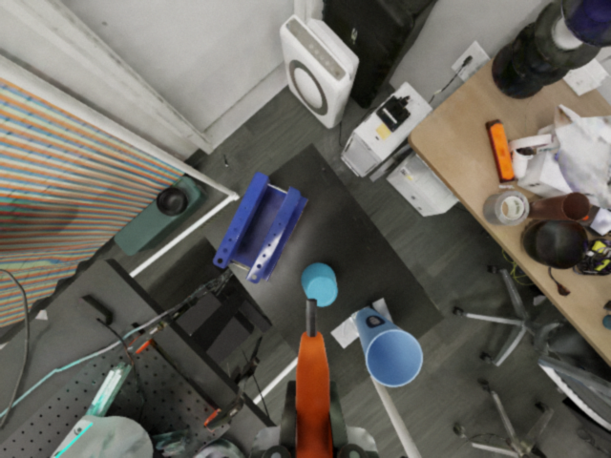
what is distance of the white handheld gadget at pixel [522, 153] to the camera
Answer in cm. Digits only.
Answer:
65.3
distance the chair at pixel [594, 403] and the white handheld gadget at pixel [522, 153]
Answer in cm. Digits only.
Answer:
117.6
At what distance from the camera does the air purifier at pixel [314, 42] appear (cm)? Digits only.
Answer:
95.6
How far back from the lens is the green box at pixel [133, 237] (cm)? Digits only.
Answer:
123.7
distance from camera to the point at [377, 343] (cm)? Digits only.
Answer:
41.0
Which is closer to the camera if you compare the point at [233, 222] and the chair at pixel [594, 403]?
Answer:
point at [233, 222]
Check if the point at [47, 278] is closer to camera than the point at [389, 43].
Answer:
no
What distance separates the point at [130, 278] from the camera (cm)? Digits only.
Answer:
44.5
